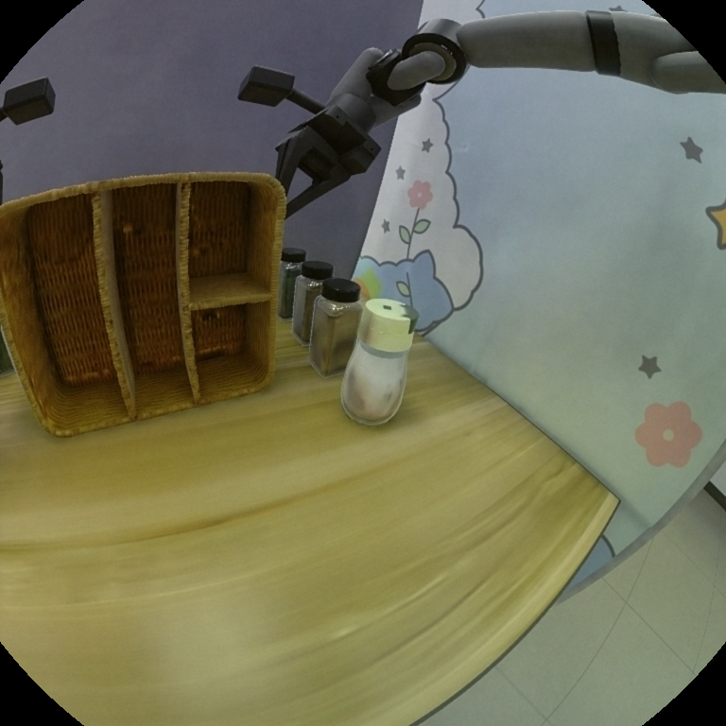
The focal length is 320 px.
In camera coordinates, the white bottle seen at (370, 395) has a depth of 27.9 cm.
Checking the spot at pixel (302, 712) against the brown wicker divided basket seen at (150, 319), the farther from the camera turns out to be the brown wicker divided basket seen at (150, 319).
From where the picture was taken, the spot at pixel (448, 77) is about 20.5 cm away.
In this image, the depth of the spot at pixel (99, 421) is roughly 22.2 cm.
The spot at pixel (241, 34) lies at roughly 26.8 cm from the camera.
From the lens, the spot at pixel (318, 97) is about 39.9 cm away.
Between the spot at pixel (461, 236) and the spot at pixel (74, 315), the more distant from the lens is the spot at pixel (461, 236).
